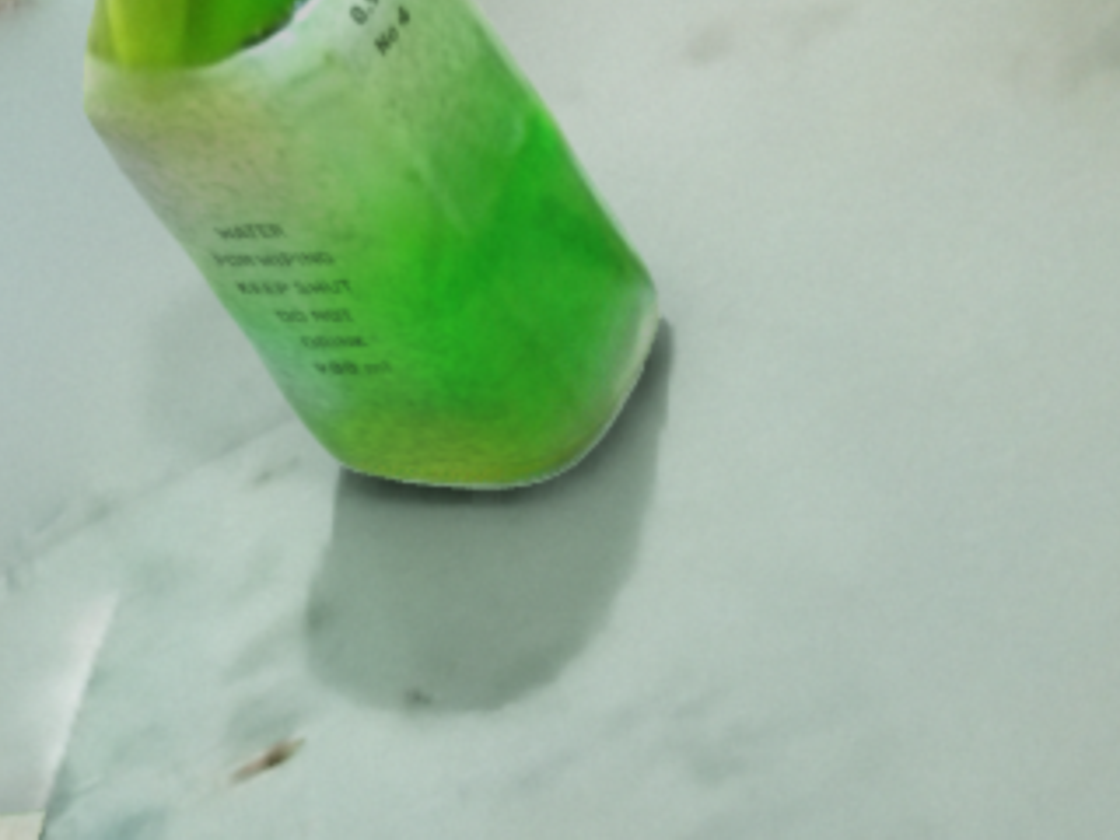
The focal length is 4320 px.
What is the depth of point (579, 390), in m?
1.088
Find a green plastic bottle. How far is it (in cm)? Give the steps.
Location: (414, 344)
Edge pixels: (213, 291), (520, 70)
Span in the image = sqrt((520 - 213)^2 + (291 - 70)^2) = 378 px
True span ≈ 9.6 cm
Depth = focal length * true span / span in the image = 4320 * 9.6 / 378 = 109.7 cm
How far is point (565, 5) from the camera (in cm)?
123.7
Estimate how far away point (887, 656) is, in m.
1.012
